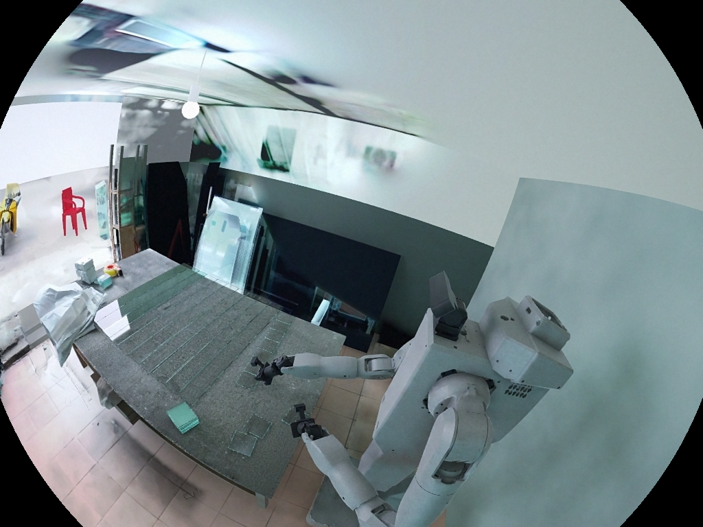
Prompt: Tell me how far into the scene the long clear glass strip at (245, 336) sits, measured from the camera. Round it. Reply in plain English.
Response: The camera is 143 centimeters from the long clear glass strip at (245, 336).

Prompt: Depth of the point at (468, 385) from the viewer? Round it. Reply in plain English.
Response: 49 centimeters or so.

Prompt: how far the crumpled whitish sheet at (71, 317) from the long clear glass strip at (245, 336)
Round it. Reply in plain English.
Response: About 116 centimeters, straight-line.

